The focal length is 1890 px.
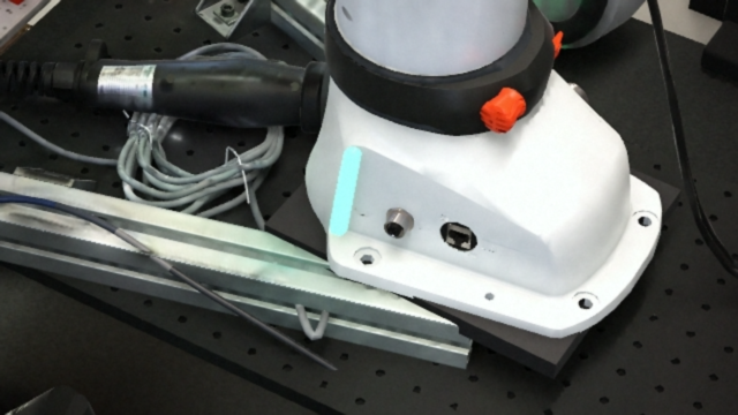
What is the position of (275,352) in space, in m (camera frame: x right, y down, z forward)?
(-0.057, 0.088, 1.149)

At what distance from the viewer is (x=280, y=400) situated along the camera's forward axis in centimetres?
113.9

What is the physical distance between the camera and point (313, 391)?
1.129 meters

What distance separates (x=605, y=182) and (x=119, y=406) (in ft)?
1.048

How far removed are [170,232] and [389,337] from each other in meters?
0.151

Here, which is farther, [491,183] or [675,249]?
[675,249]

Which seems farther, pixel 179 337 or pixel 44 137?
pixel 44 137

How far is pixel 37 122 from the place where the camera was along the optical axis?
1.281m

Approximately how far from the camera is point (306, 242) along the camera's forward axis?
1.152 metres

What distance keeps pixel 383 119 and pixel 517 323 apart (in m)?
0.144

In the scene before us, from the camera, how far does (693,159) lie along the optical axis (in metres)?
1.297

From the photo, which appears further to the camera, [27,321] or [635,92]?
[635,92]

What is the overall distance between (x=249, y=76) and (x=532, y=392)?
0.291m

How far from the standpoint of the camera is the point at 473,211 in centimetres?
109.1

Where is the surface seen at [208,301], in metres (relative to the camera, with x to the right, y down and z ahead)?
(-0.099, 0.058, 1.166)

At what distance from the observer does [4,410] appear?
3.695 feet

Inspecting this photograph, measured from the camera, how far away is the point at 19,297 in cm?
118.8
